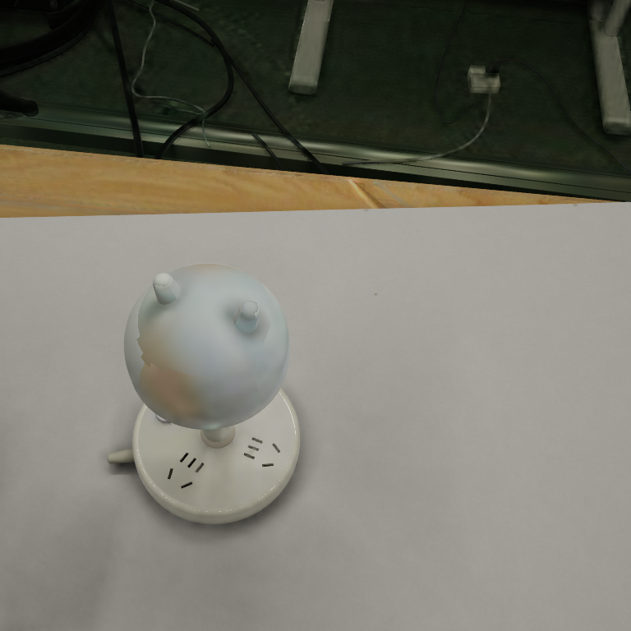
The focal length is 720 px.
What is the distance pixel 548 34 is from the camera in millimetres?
1837

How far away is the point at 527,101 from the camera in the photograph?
1.69 m

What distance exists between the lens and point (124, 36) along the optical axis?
1.71 meters

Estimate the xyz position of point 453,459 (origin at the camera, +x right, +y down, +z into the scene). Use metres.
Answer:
(0.102, 0.107, 0.534)

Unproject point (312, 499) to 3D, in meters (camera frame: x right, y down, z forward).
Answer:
(-0.002, 0.131, 0.509)

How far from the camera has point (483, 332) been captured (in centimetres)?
60.1

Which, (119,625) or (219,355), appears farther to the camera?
(119,625)

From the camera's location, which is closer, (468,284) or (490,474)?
(490,474)

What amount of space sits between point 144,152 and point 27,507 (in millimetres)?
1120

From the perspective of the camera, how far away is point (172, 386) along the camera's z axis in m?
0.36

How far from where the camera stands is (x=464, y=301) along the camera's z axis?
61.8 cm

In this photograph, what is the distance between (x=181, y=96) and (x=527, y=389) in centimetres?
126.5

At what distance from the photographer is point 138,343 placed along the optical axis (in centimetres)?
36.6

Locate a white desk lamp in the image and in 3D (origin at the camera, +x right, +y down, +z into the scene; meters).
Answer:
[215, 465], at (-0.068, 0.103, 0.492)

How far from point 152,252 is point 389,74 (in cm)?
124.1

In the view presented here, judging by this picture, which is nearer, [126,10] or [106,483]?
[106,483]

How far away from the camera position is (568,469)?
536 mm

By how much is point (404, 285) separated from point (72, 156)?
35.3 centimetres
